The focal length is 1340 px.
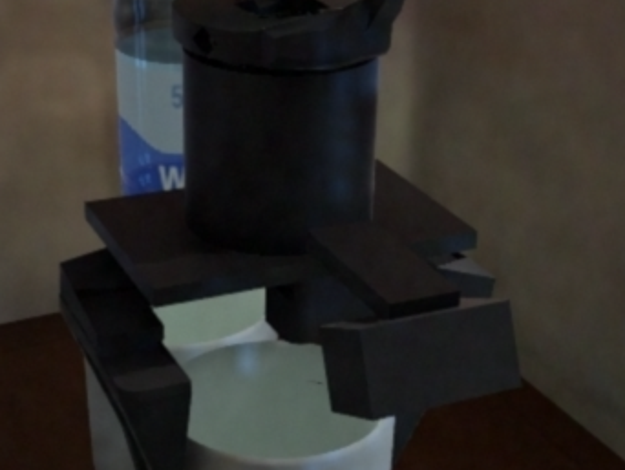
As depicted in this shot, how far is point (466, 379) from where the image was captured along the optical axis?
328 millimetres

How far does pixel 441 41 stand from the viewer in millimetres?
672

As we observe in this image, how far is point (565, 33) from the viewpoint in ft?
1.90

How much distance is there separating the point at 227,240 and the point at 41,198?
31.3 centimetres

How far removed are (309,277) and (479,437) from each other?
24.8cm

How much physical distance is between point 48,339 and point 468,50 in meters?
0.26

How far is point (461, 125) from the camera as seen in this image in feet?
2.20

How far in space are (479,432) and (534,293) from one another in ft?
0.24

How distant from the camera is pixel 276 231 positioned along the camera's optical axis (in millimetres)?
380

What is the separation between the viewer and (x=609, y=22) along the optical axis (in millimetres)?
550

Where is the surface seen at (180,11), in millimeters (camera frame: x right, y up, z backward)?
(-37, 62, -372)

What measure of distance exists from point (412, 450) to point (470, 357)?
10.78 inches

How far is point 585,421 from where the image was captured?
61.8 centimetres

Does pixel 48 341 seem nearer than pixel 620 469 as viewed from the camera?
No

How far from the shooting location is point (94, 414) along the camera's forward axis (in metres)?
0.53

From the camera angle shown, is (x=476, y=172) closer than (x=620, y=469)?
No

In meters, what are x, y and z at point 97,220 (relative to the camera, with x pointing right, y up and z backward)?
(-0.064, 0.004, -0.404)

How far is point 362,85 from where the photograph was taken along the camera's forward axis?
14.73 inches

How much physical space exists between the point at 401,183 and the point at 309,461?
0.10 meters

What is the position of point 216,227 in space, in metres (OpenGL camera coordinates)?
(-0.027, 0.002, -0.385)
